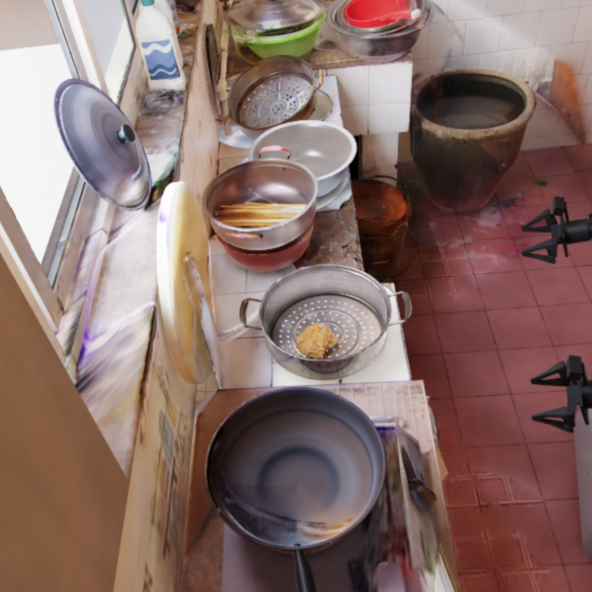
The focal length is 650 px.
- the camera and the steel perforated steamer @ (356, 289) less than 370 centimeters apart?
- yes
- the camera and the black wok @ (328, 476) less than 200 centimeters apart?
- yes
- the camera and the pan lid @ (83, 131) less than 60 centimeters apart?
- no
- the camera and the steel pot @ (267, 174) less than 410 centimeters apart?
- yes
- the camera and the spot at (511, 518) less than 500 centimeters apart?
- yes
